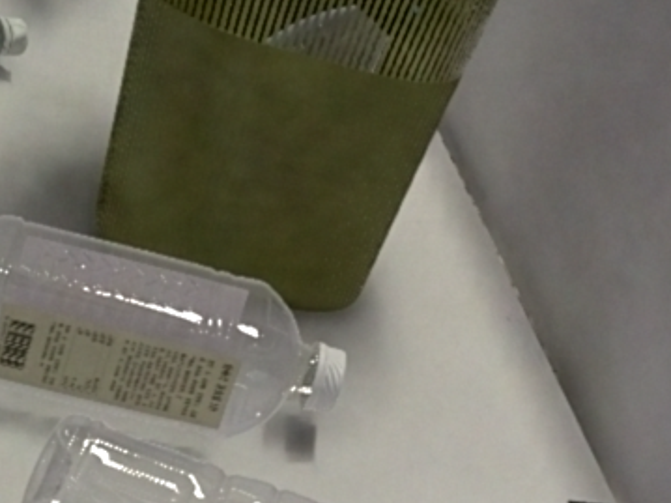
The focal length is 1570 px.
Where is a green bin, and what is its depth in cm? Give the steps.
Pixel: (309, 197)
Opposite edges: (136, 6), (448, 102)
Size in the image = √((448 - 136)² + (102 - 6)²) = 326 px
True size ≈ 21.6 cm
Distance = focal length × true size / size in the image = 1570 × 21.6 / 326 = 104.0 cm
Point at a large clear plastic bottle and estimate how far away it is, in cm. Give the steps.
Pixel: (199, 361)
Opposite edges: (119, 414), (159, 254)
Size in the image = √((159 - 119)² + (414 - 254)²) = 165 px
True size ≈ 9.7 cm
Distance = focal length × true size / size in the image = 1570 × 9.7 / 165 = 92.3 cm
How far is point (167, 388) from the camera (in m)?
0.920
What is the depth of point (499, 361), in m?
1.151
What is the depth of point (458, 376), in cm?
111.3
